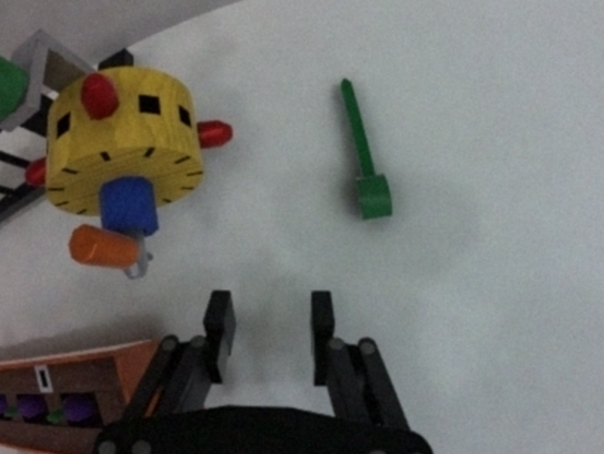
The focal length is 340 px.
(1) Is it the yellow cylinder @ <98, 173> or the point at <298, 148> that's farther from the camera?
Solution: The point at <298, 148>.
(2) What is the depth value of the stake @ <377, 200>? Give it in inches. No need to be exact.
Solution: Approximately 6 in.
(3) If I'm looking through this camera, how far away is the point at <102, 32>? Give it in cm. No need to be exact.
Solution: Approximately 20 cm.
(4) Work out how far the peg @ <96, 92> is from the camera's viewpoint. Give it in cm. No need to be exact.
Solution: Approximately 9 cm.
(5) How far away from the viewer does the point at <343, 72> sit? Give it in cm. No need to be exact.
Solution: Approximately 18 cm.
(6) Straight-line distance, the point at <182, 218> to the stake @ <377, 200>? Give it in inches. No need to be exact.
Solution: Approximately 4 in.
